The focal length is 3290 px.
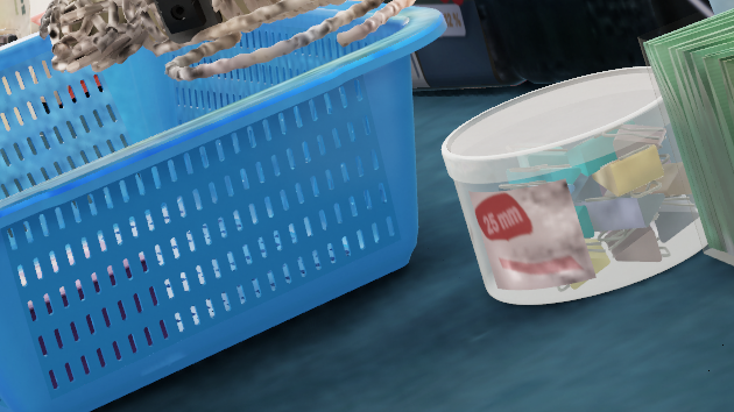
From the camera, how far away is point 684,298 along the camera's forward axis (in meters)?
1.263

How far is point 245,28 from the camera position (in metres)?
1.302

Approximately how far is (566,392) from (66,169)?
510mm

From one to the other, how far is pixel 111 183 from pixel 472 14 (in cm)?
38.1

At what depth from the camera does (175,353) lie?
1375mm

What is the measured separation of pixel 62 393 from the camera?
135.3 cm

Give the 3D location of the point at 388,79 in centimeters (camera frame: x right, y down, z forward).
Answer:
(0.9, -5.3, 138.8)

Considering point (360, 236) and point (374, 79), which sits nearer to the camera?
point (374, 79)

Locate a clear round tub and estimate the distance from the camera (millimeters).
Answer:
(563, 217), 1289 millimeters

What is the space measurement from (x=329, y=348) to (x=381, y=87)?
117 mm

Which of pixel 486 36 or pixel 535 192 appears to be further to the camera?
pixel 486 36

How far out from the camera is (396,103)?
1394 millimetres

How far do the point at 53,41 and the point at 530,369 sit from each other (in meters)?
0.241

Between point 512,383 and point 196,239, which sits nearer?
point 512,383

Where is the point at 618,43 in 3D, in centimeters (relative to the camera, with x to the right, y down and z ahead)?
(12.2, -7.9, 160.1)

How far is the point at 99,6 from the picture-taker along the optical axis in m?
1.307

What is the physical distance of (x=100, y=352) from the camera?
53.76 inches

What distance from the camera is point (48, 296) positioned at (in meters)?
1.337
